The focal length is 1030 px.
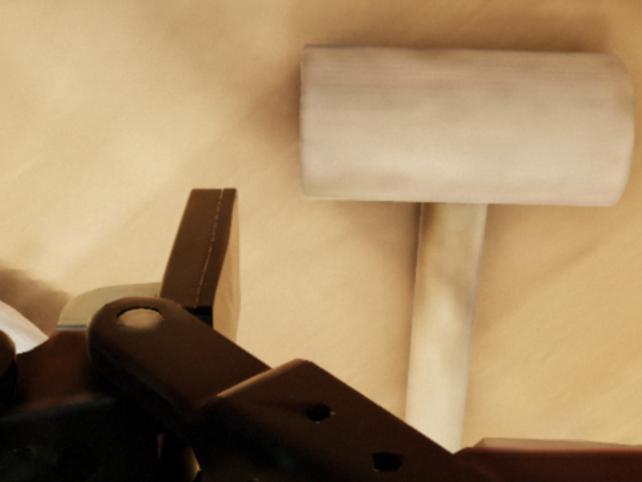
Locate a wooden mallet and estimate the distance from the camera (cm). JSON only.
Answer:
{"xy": [448, 109], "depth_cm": 19.0}

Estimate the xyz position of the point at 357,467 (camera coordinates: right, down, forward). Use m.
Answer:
(0.003, 0.019, 0.084)

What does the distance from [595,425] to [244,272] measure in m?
0.096

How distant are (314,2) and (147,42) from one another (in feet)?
0.116

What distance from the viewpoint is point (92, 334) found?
0.111m

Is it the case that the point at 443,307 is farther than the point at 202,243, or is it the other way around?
the point at 443,307

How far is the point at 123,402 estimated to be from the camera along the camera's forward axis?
11.0cm

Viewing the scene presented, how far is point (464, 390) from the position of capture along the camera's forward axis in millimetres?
234

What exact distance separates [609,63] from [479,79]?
2.6 centimetres

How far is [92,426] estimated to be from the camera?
0.361 feet

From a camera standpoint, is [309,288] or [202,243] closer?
[202,243]

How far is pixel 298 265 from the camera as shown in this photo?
0.769ft

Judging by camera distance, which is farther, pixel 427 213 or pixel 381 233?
pixel 381 233

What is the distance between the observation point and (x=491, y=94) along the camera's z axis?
190mm

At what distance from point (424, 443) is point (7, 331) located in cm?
15.4

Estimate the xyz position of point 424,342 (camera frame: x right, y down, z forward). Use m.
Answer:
(0.023, 0.022, 0.224)

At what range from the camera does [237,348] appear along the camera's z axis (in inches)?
4.24

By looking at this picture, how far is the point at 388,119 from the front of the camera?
0.189 metres
